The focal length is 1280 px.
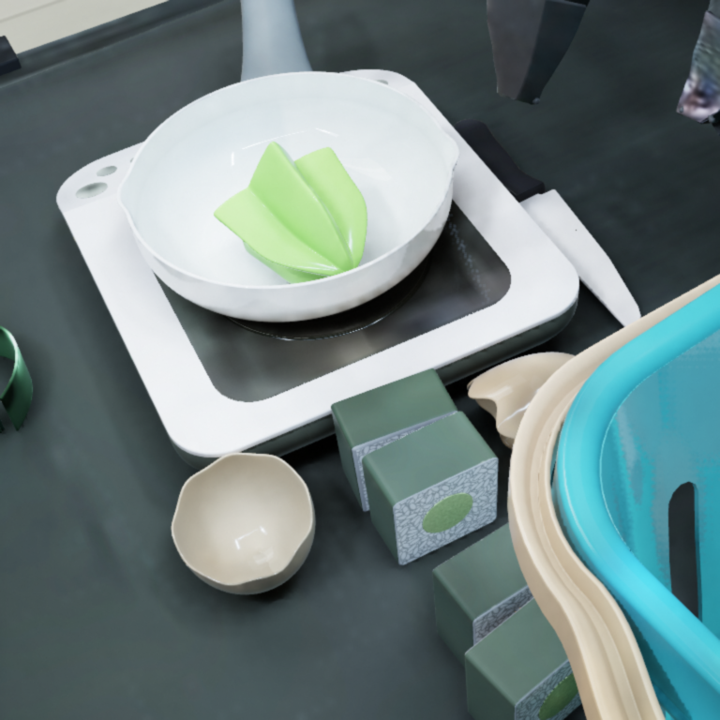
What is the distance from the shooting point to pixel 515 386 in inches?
16.20

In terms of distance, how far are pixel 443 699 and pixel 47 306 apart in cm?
23.4

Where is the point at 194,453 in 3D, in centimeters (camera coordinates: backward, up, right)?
(-41.5, -3.0, -5.4)

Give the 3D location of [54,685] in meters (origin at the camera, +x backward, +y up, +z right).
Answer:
(-0.402, -0.102, -0.096)

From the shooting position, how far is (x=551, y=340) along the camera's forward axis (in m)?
0.477

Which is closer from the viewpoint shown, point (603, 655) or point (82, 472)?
point (603, 655)

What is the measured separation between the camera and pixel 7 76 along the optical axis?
2.043 feet

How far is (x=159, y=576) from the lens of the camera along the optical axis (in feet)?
1.394

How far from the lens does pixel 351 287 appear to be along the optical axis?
16.57 inches

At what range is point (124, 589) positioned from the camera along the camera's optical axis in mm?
423

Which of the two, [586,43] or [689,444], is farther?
[586,43]

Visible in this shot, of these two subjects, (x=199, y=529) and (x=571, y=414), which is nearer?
(x=571, y=414)

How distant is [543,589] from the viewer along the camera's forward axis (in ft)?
0.861

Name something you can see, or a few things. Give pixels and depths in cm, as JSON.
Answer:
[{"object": "green sushi slice", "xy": [444, 462], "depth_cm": 39.8}, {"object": "beige half egg shell", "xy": [234, 501], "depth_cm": 42.7}, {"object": "green food", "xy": [284, 196], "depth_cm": 43.4}, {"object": "green band", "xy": [21, 395], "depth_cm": 46.9}]

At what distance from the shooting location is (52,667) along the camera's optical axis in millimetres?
406

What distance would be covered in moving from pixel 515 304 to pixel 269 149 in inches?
3.93

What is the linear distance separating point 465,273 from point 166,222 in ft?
0.372

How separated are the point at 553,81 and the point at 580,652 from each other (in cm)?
38.0
